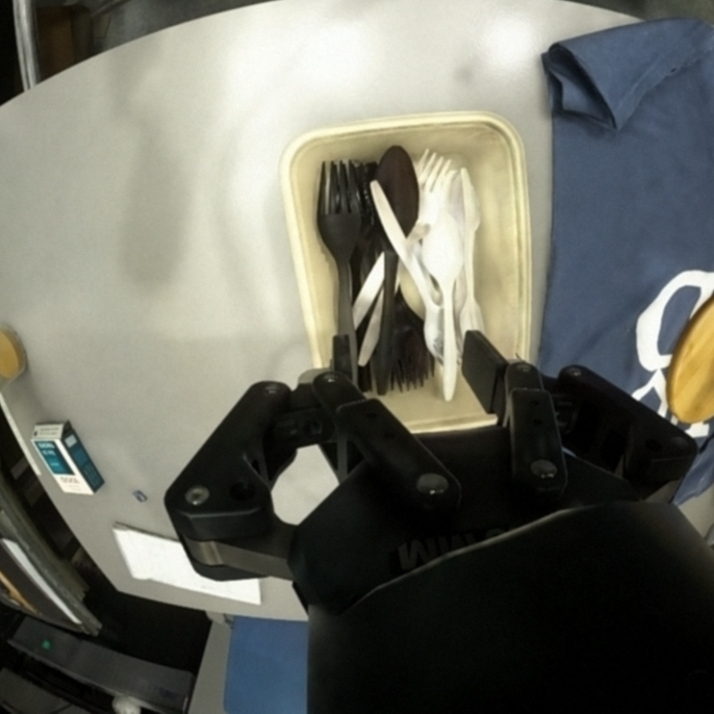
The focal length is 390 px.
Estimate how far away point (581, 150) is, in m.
0.24
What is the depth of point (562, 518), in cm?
3.8
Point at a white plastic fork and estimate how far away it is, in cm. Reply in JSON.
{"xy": [426, 196], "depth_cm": 25.5}
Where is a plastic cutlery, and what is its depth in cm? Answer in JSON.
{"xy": [370, 218], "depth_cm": 24.8}
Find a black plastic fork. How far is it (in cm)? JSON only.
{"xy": [410, 337], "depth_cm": 27.8}
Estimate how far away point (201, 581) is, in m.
0.45
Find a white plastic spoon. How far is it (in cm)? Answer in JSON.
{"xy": [443, 245], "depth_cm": 26.1}
